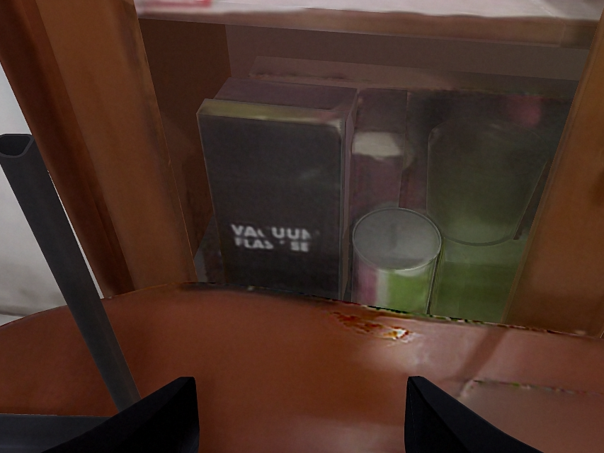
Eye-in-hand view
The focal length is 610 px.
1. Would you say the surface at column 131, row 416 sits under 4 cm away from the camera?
No.
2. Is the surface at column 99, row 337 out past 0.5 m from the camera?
No.
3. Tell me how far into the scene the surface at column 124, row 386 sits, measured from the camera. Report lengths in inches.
Approximately 12.1 in.
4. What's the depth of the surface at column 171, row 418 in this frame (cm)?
Approximately 9.4 cm.
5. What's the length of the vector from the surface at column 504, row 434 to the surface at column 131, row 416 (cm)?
Approximately 5.0 cm.
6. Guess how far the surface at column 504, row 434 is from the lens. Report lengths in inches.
Approximately 3.0 in.
